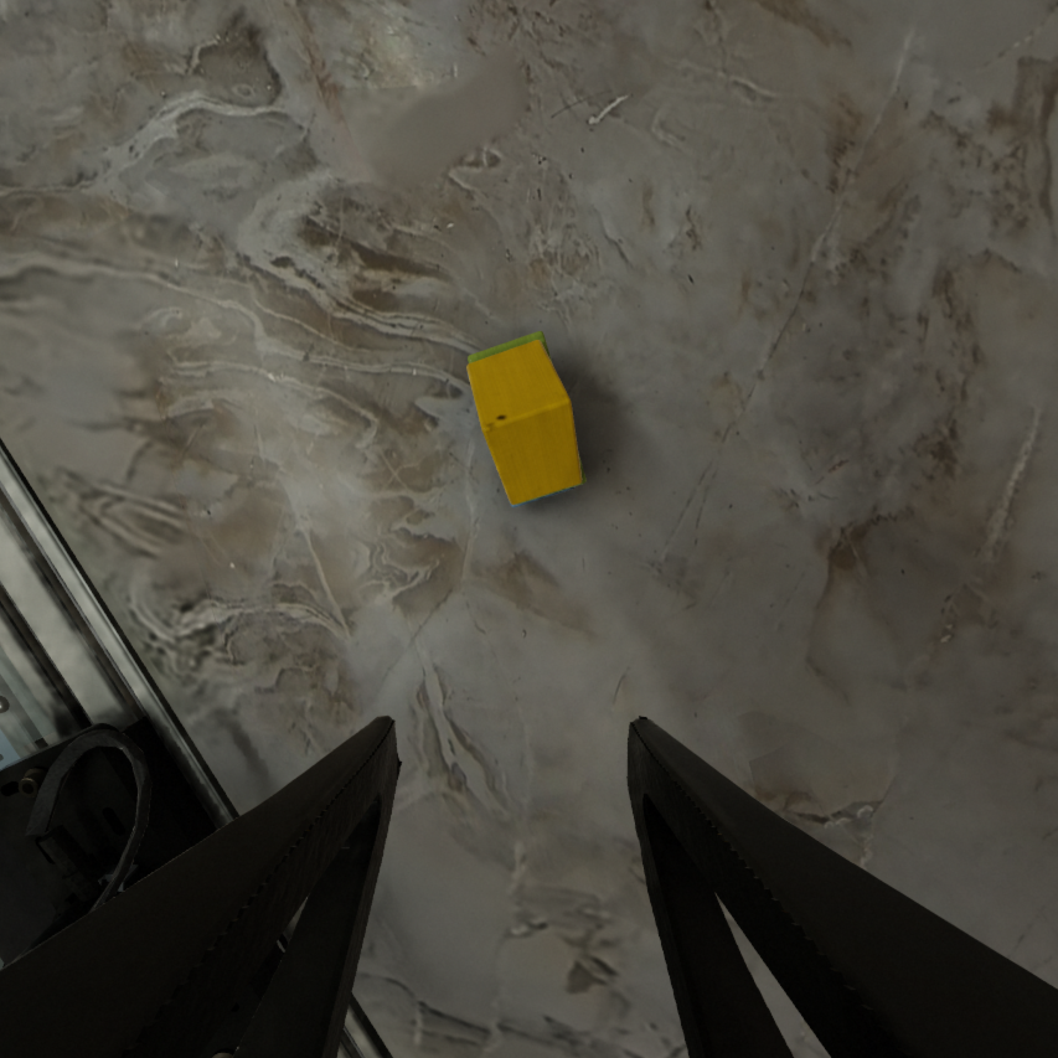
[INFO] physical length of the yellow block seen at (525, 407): 5.3 cm
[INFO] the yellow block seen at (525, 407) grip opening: 2.8 cm
